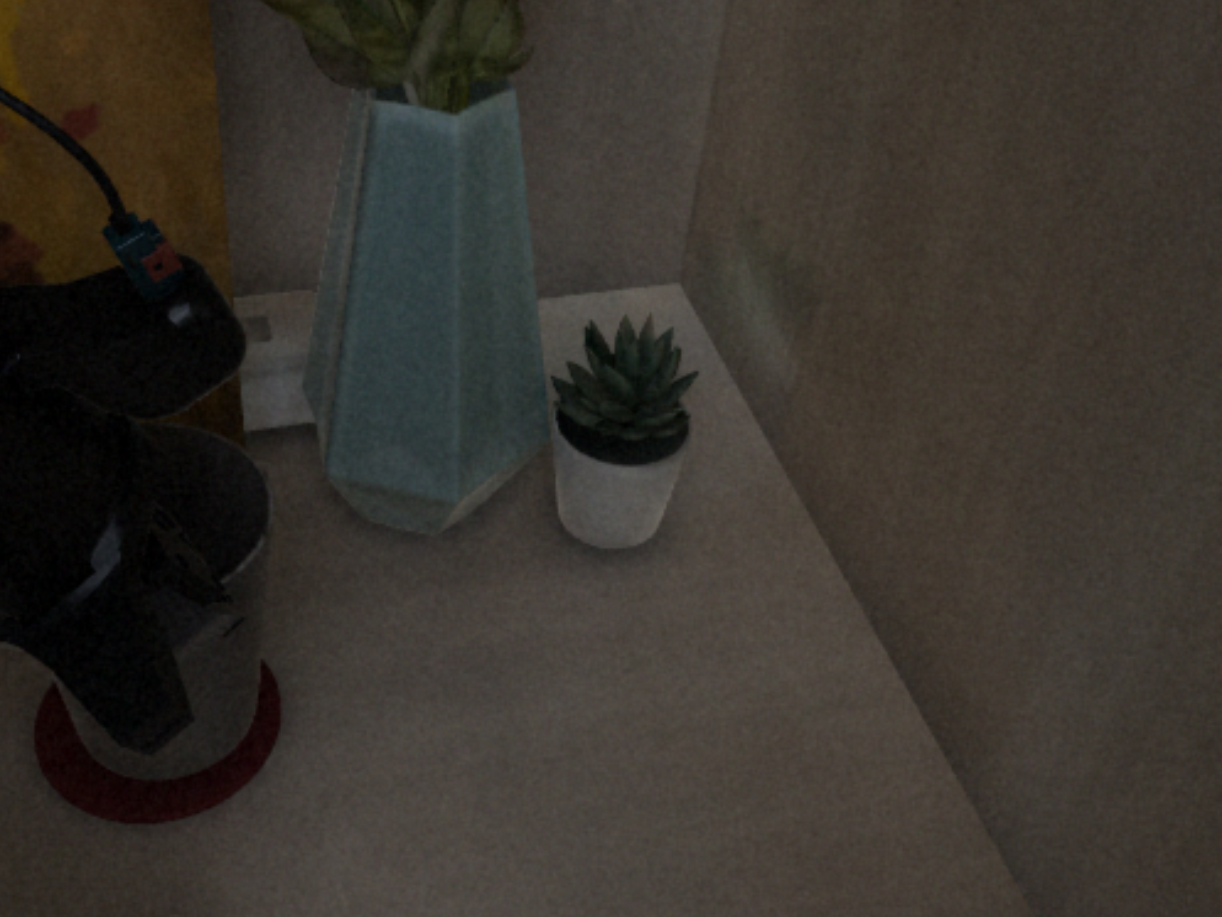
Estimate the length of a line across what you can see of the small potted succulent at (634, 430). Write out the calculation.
Physical size ≈ 5.9 cm
Edge pixels: (553, 430), (693, 430)
Size in the image = 693 − 553 = 140 px
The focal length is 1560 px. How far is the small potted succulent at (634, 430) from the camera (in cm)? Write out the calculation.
Depth = focal length × physical size / size in the image = 1560 × 5.9 / 140 = 65.7 cm
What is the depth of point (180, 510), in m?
0.561
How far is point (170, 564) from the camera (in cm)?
42.1
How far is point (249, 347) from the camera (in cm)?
69.4
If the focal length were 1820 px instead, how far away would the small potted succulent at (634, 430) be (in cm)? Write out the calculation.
Depth = focal length × physical size / size in the image = 1820 × 5.9 / 140 = 76.7 cm
